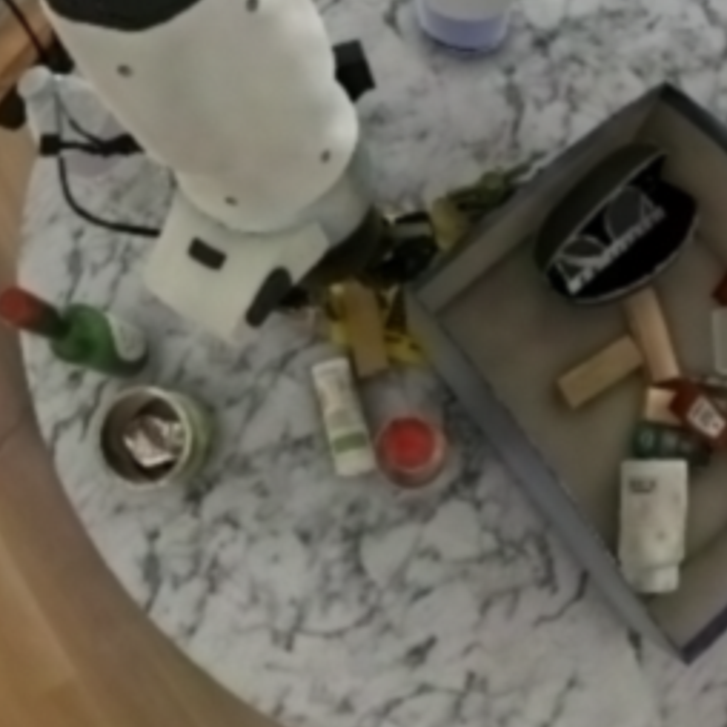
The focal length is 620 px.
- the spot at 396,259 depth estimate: 0.435 meters.
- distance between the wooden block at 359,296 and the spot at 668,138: 0.294 meters.
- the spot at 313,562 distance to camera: 0.481 meters.
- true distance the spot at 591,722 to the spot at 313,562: 0.276 meters.
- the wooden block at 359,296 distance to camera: 0.499 meters.
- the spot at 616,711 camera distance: 0.438 meters.
